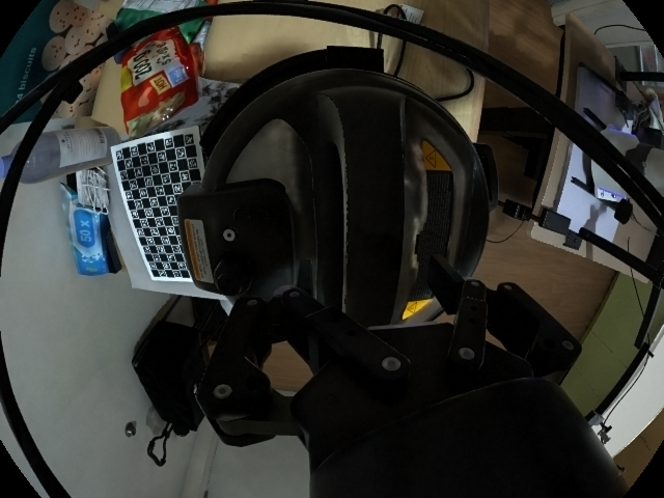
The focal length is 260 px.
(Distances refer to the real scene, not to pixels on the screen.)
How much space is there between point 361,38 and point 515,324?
1.532 feet

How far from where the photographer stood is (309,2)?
0.183ft

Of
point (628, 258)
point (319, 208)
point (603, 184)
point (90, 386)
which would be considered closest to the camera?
point (319, 208)

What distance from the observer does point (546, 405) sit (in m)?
0.031

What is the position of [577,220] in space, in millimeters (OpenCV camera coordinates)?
(593, -69, 439)

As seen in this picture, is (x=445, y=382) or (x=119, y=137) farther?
(x=119, y=137)

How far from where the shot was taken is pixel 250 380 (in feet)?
0.230

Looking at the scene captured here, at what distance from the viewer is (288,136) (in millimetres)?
166

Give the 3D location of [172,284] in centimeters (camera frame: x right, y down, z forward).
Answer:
(-35.3, 7.9, 50.8)

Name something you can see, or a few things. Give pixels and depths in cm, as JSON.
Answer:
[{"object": "red snack bag", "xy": [173, 83], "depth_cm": 30.8}, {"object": "blue wet wipes pack", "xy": [92, 253], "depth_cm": 41.2}]

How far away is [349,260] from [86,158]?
1.591 feet

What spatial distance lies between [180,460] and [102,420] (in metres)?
0.798

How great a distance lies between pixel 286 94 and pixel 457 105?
1.289 ft

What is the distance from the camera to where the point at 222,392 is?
0.206 ft

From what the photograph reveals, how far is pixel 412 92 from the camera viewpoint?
16.1 centimetres

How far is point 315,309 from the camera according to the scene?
0.338 ft

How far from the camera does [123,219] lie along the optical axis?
435mm

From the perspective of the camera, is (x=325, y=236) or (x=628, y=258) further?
(x=628, y=258)
